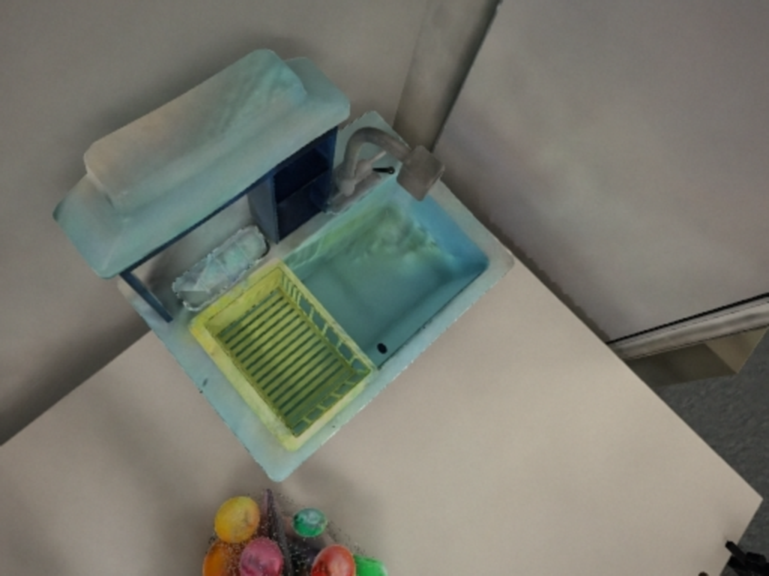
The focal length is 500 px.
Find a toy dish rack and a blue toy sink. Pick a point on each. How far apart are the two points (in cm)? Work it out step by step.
Toy dish rack: pixel (205, 330), depth ≈ 55.3 cm
Blue toy sink: pixel (182, 186), depth ≈ 37.7 cm
Gap across the image ≈ 13.2 cm
Depth gap = 55.3 − 37.7 = 17.6 cm
Straight-line distance = √(gap across the image² + depth gap²) = √(13.2² + 17.6²) = 22.0 cm
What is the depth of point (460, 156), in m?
0.827
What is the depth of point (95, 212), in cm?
36.4
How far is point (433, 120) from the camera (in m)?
0.822
